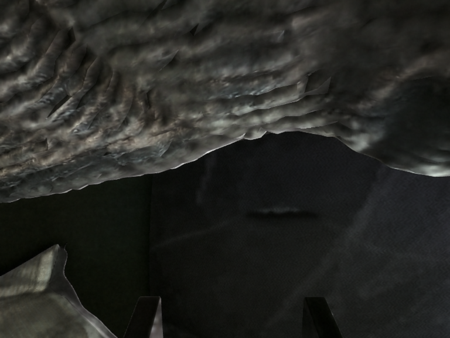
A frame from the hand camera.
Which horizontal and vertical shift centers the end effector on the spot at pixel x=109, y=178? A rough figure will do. 7 centimetres to the left, then 3 centimetres up
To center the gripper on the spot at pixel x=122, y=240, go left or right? left
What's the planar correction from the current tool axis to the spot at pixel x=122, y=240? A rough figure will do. 14 centimetres to the left, then 13 centimetres down
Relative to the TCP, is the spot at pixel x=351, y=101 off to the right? yep
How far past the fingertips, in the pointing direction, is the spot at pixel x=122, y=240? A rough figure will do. ~32 centimetres
